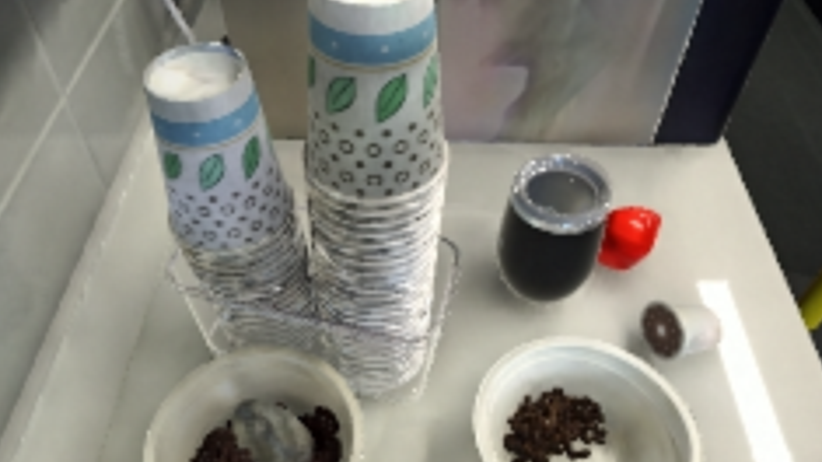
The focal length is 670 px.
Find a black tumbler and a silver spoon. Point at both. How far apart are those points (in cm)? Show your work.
Black tumbler: pixel (526, 239), depth ≈ 54.1 cm
Silver spoon: pixel (288, 453), depth ≈ 50.3 cm
Offset across the image ≈ 24.8 cm
Depth offset = 54.1 - 50.3 = 3.8 cm
Distance = sqrt(offset across the image^2 + depth offset^2) = sqrt(24.8^2 + 3.8^2) = 25.1 cm
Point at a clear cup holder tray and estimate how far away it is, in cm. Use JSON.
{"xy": [271, 327], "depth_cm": 51.1}
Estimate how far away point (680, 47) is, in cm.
65.2
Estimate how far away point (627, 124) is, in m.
0.723
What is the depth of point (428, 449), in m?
0.523
